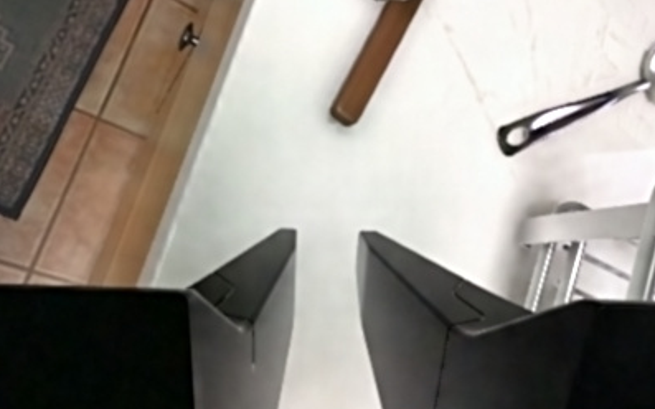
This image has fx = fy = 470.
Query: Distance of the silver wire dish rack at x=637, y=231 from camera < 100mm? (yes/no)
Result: no
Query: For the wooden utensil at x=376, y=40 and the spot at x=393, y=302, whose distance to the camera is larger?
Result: the wooden utensil at x=376, y=40
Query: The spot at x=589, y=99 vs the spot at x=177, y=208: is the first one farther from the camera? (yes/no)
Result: yes
